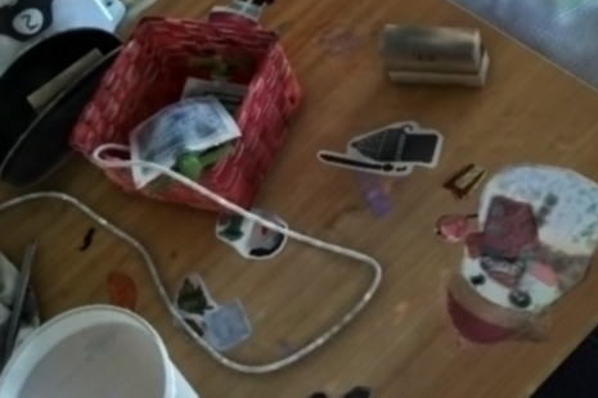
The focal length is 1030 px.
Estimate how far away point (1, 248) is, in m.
0.861
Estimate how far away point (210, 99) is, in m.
0.804
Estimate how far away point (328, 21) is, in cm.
89.2
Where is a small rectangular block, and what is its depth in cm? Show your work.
Position in the image: (462, 40)
Edges: (379, 41), (479, 46)
Span in the image = √((479 - 379)² + (46 - 41)²) = 100 px
True span ≈ 7.7 cm
Distance from the camera = focal length × true span / span in the image = 1030 × 7.7 / 100 = 79.3 cm
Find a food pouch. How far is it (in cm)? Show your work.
Position in the image: (196, 129)
Edges: (131, 156), (224, 110)
Span in the image = √((224 - 131)² + (156 - 110)²) = 104 px
True span ≈ 7.7 cm
Distance from the camera = focal length × true span / span in the image = 1030 × 7.7 / 104 = 76.3 cm
